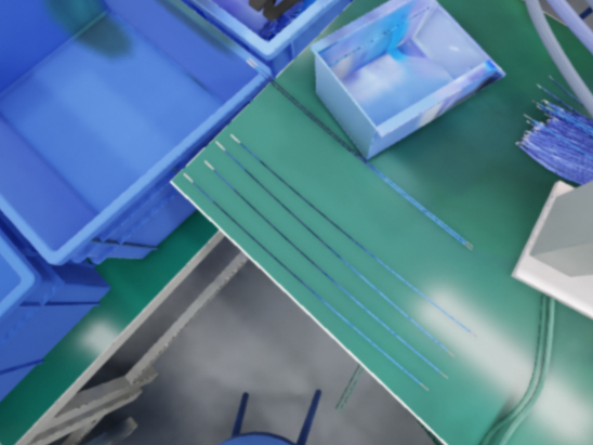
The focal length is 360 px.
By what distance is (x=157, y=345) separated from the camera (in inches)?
41.25

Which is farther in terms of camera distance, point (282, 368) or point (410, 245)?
point (282, 368)

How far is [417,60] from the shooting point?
1.493ft

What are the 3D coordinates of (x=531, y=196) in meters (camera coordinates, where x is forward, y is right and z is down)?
(0.409, 0.273, -0.030)

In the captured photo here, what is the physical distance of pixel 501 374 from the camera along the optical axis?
37.2 centimetres

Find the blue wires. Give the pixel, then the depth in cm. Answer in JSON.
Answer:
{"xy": [579, 175], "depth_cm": 40.2}

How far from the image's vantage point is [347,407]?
113.2cm

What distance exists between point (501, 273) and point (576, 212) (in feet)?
0.313

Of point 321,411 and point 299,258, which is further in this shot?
point 321,411

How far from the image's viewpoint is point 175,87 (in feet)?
2.613

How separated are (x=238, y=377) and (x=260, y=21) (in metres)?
1.028

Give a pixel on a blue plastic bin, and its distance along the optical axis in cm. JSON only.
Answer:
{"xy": [416, 50], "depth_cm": 45.8}

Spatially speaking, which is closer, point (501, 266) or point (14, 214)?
point (501, 266)

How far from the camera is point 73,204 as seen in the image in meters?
0.692

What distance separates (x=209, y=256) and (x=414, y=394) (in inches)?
39.27

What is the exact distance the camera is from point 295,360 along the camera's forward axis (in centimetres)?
117.5

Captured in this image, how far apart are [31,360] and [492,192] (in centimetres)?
80.6

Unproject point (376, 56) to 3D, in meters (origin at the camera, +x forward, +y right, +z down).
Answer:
(0.454, 0.103, -0.215)

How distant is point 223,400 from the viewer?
45.93 inches
